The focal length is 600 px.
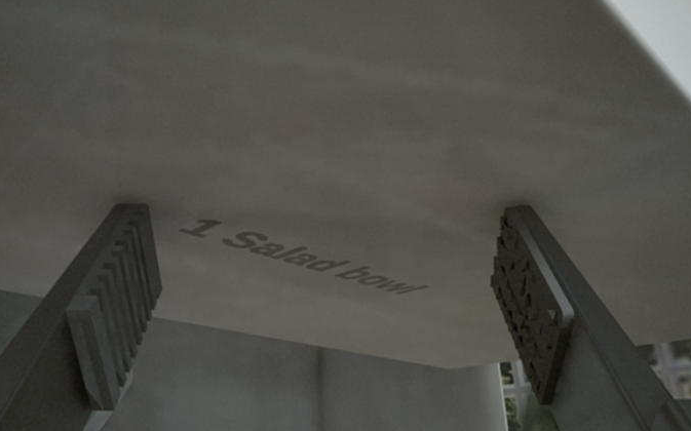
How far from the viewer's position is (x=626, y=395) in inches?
3.37

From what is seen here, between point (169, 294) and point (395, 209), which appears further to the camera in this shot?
point (169, 294)

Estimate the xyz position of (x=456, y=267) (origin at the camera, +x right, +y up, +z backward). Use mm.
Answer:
(32, -15, -176)

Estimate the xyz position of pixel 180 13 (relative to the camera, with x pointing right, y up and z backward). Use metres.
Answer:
(-0.021, 0.026, -0.076)

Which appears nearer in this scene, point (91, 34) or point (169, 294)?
point (91, 34)

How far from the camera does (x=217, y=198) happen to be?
0.129m

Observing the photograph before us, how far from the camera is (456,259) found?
0.553ft

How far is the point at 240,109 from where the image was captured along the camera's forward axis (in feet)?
0.318

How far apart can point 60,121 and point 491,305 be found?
0.162 metres

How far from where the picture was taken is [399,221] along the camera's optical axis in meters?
0.142

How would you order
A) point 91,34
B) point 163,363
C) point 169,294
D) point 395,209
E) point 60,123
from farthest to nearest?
point 163,363 > point 169,294 > point 395,209 > point 60,123 > point 91,34

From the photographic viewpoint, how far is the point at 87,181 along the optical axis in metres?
0.121

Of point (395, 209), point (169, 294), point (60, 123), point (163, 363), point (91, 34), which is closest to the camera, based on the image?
point (91, 34)

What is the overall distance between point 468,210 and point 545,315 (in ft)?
0.112

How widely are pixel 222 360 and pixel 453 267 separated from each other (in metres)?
0.376

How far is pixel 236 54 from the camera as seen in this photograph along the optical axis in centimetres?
8.4

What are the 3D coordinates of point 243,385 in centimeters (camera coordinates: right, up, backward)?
(-8.8, -14.8, -51.7)

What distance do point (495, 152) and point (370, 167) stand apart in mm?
24

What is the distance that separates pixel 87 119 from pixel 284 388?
484 mm

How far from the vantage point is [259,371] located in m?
0.534

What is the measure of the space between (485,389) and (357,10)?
1.412 ft

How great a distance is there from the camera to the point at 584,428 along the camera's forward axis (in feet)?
0.323
